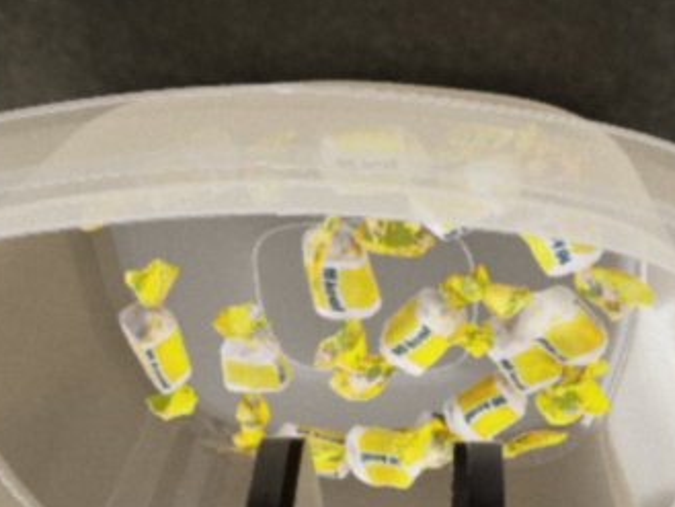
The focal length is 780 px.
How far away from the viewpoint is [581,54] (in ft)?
0.492

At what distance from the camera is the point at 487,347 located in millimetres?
191

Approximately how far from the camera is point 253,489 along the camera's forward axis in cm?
10.8

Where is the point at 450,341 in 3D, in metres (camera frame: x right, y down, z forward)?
(0.028, 0.022, 0.188)

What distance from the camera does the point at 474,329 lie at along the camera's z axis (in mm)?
189

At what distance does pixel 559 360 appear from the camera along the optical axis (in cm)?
19.2

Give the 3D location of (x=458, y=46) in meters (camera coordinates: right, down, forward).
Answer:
(0.024, -0.041, 0.153)

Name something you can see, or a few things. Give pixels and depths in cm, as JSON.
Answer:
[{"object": "yellow sweet", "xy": [341, 255], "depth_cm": 17.9}]

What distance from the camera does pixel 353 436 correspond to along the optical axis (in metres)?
0.220

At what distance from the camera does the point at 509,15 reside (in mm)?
147

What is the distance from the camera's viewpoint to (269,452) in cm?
11.2
